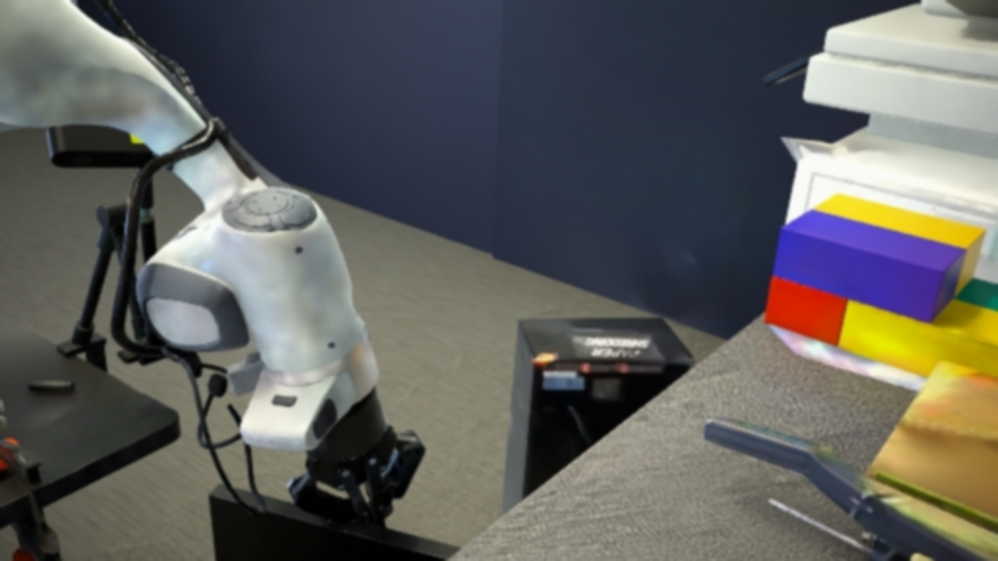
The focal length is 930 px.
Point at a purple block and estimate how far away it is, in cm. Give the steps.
Pixel: (902, 278)
Endpoints: (778, 242), (955, 288)
Span in pixels = √((955 - 778)² + (288 - 242)²) = 183 px
Real span ≈ 20.5 cm
Depth = focal length × real span / span in pixels = 930 × 20.5 / 183 = 104.2 cm
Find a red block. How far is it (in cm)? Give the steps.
Pixel: (785, 304)
Endpoints: (767, 299), (843, 323)
Span in pixels = √((843 - 767)² + (323 - 299)²) = 80 px
Real span ≈ 9.7 cm
Depth = focal length × real span / span in pixels = 930 × 9.7 / 80 = 112.8 cm
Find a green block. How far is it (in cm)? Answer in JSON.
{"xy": [980, 296], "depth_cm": 112.6}
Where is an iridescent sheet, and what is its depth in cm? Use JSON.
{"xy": [799, 343], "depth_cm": 113.6}
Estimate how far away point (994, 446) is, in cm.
85.5
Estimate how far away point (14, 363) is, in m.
1.155
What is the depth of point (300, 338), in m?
0.724
